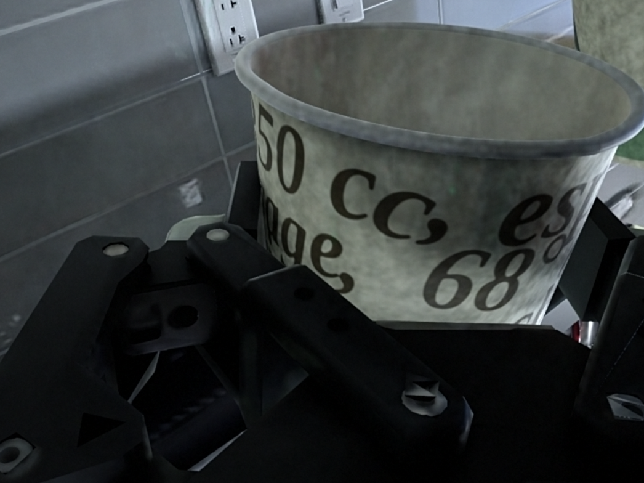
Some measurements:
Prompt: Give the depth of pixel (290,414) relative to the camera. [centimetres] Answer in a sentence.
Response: The depth of pixel (290,414) is 8.6 cm.

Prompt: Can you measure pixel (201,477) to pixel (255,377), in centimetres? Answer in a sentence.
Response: Measured point to point, pixel (201,477) and pixel (255,377) are 3.0 cm apart.

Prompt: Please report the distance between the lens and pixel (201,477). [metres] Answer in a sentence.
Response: From where the picture was taken, pixel (201,477) is about 0.076 m away.

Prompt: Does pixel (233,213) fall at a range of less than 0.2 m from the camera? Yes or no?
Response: yes

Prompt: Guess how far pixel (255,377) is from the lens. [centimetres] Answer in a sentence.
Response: Pixel (255,377) sits 10.6 cm from the camera.

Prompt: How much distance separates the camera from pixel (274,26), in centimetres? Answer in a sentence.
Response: Pixel (274,26) sits 76.5 cm from the camera.

